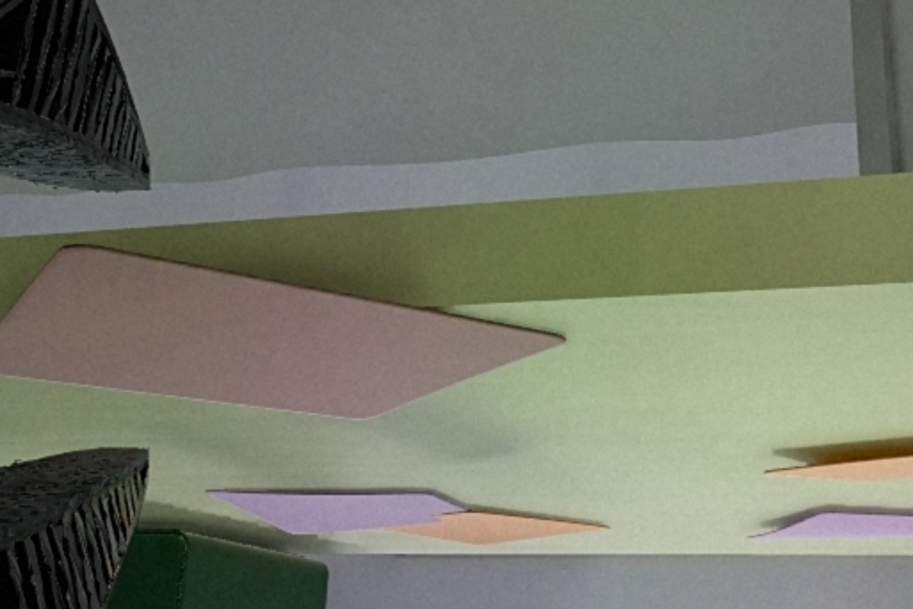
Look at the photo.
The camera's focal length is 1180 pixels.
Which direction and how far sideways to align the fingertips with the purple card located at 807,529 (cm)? right: 14.7
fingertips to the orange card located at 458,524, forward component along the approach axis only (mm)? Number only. 383
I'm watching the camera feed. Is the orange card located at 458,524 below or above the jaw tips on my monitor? below
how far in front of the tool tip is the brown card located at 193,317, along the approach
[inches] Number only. 1.2
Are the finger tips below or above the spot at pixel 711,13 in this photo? below
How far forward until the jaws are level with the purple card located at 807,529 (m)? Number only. 0.362
